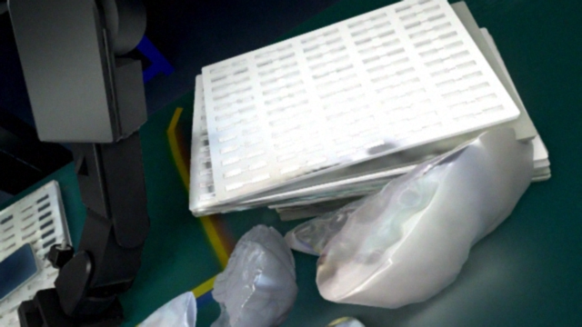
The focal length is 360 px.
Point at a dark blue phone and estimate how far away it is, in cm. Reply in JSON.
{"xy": [15, 271], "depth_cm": 62.7}
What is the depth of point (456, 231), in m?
0.375
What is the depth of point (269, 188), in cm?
48.2
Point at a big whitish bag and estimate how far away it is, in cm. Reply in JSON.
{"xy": [412, 229], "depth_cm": 33.8}
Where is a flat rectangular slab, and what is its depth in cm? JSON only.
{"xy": [284, 215], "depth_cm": 57.9}
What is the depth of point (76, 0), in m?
0.329
